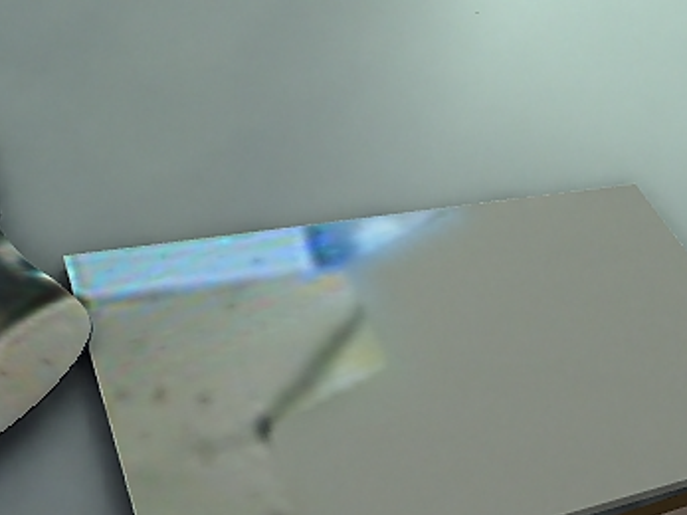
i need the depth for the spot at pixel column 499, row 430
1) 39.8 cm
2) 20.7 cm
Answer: 1
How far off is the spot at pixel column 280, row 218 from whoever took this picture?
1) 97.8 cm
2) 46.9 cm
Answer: 2
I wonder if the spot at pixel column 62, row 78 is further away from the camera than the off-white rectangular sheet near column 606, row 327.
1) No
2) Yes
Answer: 2
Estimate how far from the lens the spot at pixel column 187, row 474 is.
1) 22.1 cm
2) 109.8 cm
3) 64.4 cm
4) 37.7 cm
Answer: 4
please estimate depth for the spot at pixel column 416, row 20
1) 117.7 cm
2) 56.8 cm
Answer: 2
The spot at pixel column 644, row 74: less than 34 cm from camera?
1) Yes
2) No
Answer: 2
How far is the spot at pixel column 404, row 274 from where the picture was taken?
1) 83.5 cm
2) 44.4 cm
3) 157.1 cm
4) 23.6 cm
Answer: 2
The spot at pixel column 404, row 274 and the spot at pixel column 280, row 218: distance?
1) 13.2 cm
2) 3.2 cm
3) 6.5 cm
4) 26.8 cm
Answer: 3
